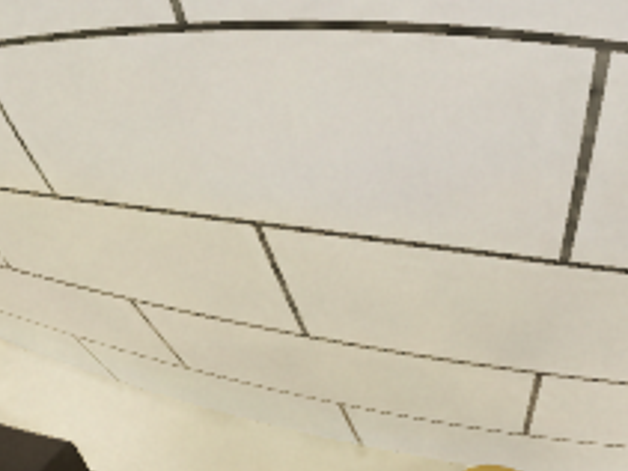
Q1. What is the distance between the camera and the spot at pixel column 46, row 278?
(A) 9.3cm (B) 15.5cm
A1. (B) 15.5cm

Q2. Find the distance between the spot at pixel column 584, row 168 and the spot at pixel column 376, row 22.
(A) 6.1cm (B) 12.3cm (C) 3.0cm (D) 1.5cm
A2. (C) 3.0cm

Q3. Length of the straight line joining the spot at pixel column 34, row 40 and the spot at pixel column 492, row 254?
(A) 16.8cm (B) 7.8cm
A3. (B) 7.8cm

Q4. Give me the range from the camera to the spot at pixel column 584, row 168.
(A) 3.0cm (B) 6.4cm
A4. (B) 6.4cm

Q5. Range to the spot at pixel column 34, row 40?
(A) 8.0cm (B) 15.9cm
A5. (A) 8.0cm

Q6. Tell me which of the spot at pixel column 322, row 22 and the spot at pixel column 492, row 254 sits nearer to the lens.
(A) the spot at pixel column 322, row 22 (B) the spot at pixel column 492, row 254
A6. (A) the spot at pixel column 322, row 22

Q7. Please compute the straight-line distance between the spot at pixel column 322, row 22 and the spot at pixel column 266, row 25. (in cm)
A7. 0.7cm

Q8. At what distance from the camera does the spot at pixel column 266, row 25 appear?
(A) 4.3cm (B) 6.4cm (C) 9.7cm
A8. (B) 6.4cm

